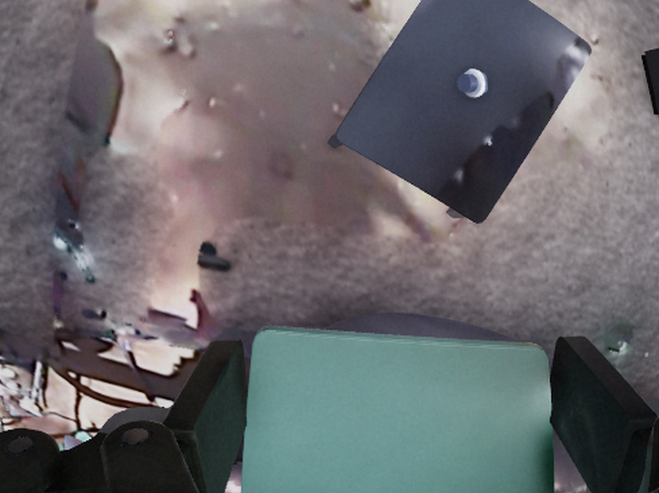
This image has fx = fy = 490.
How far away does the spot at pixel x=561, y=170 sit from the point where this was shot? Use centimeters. Looking through the camera, the spot at pixel x=561, y=170 is about 69.9cm away.
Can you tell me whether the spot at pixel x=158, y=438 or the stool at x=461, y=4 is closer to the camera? Looking at the spot at pixel x=158, y=438 and the stool at x=461, y=4, what sits nearer the lens is the spot at pixel x=158, y=438.
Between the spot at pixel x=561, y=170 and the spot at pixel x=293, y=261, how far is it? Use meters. The 3D distance between the spot at pixel x=293, y=261 and the spot at pixel x=561, y=170 comes to 0.444m.
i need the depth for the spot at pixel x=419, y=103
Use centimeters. Looking through the camera, the spot at pixel x=419, y=103 is about 49.8cm away.
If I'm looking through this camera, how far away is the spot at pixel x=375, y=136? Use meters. The camera sees the spot at pixel x=375, y=136 at a depth of 0.510m.
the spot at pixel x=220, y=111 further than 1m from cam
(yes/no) No.
